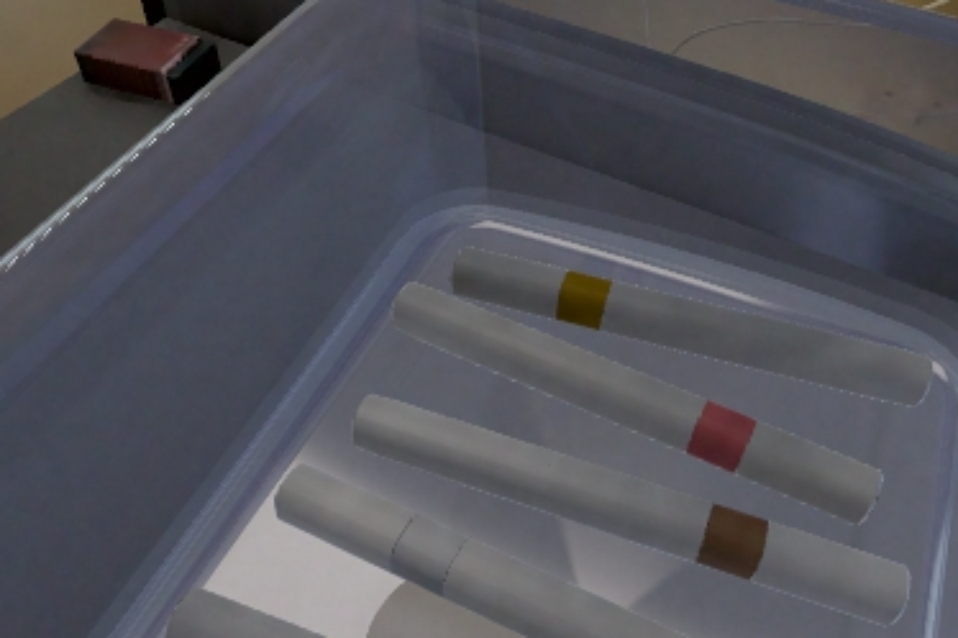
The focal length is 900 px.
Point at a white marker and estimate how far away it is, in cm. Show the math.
Location: (849, 500)
Edges: (523, 354), (875, 501)
Apparent size = √((875 - 523)² + (501 - 354)²) = 381 px
True size ≈ 8.6 cm
Depth = focal length × true size / apparent size = 900 × 8.6 / 381 = 20.3 cm
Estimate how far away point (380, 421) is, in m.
0.20
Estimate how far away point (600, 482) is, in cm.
19.5
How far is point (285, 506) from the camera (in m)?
0.19
